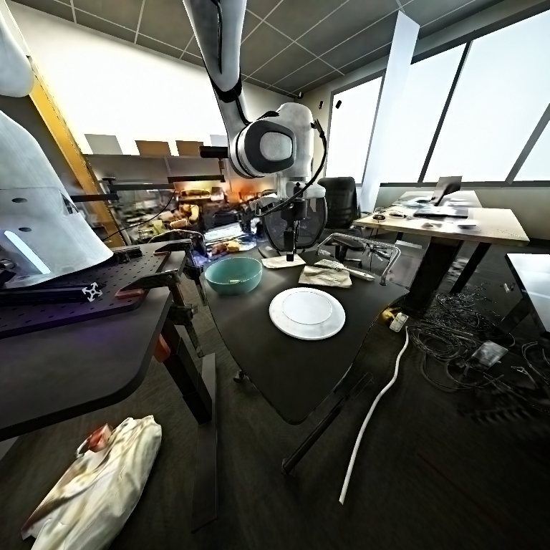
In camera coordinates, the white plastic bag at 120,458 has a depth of 62.4 centimeters.
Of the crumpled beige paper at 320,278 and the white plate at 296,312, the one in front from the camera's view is the white plate.
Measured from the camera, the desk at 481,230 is 83.5 centimeters away.
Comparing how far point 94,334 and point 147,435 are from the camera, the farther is point 147,435.
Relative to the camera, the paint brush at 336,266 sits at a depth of 59.9 centimeters.
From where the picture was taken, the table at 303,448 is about 62.6 centimeters away.
